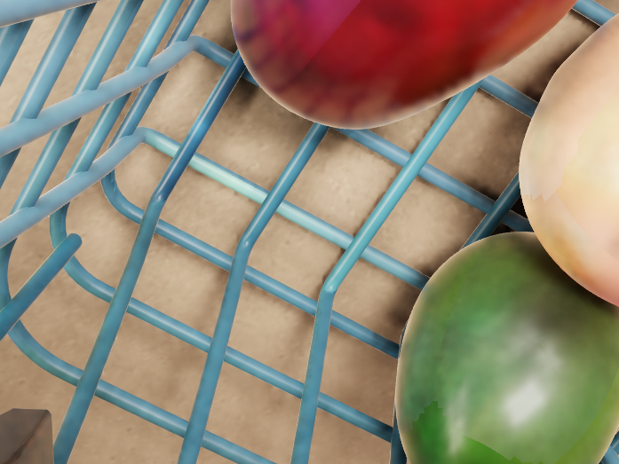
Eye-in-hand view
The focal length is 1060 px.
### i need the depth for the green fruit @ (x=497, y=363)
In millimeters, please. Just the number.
250

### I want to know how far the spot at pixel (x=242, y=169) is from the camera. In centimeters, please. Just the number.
29.7

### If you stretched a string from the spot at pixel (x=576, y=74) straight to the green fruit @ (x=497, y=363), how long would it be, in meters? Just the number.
0.069

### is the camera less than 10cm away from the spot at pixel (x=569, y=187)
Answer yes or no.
No

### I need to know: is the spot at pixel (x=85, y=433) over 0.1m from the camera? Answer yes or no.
Yes

